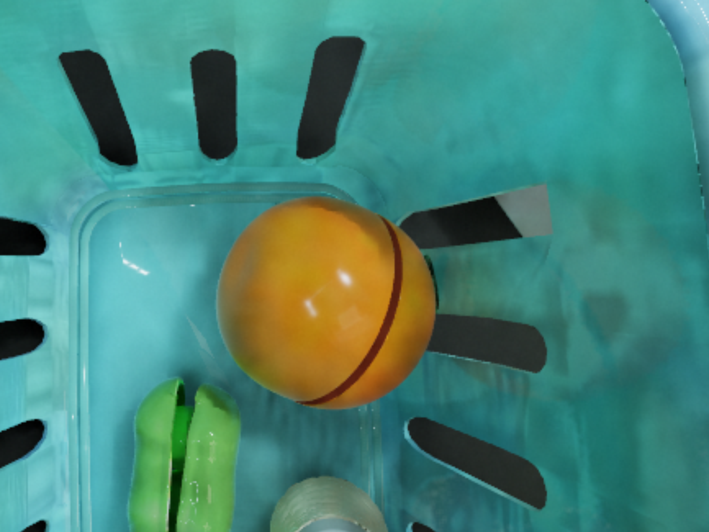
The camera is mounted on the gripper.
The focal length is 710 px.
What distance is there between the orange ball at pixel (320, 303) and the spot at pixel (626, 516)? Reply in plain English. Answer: I'd say 7.4cm.
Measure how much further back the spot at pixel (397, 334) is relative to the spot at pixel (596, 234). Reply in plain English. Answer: By about 3.7cm.
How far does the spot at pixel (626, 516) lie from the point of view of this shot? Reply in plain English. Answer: I'd estimate 15.2cm.
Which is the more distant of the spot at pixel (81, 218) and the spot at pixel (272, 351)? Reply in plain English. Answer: The spot at pixel (81, 218), it's more distant.
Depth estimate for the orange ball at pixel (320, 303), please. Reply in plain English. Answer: The orange ball at pixel (320, 303) sits about 18.2cm away.
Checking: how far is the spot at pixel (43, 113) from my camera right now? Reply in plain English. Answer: Maybe 17.7cm.
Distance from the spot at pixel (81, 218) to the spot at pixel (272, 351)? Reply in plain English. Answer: They're about 9.1cm apart.
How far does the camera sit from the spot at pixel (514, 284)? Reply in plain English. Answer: 18.3cm, roughly.
